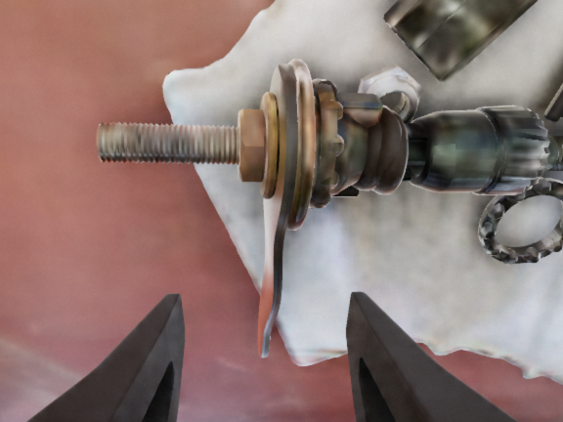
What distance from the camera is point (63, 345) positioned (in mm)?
181

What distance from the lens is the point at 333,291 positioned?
0.549ft

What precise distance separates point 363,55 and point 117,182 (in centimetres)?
8.2

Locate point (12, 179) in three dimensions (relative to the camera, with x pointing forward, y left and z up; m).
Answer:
(0.142, 0.082, 0.010)

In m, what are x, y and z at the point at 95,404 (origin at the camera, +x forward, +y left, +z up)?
(0.064, 0.026, -0.027)

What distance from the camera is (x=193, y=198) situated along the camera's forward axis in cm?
14.7

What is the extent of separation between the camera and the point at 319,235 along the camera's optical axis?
6.06 inches

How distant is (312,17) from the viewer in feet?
0.385

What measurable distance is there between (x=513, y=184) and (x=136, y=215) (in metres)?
0.111

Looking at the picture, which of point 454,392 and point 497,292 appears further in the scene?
point 497,292

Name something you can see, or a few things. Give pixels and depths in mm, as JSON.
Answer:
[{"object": "metal bike component", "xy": [280, 127], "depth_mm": 101}, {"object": "large ball cage", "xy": [562, 193], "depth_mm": 141}]

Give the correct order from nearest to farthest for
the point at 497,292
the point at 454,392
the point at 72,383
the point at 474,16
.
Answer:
1. the point at 454,392
2. the point at 474,16
3. the point at 497,292
4. the point at 72,383

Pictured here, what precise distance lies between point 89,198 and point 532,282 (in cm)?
15.7

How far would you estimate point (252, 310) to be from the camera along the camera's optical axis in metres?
0.174

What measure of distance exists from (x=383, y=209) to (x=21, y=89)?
0.367ft

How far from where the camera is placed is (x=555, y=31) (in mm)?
121

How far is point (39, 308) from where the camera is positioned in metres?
0.170

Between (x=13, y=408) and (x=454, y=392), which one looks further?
(x=13, y=408)
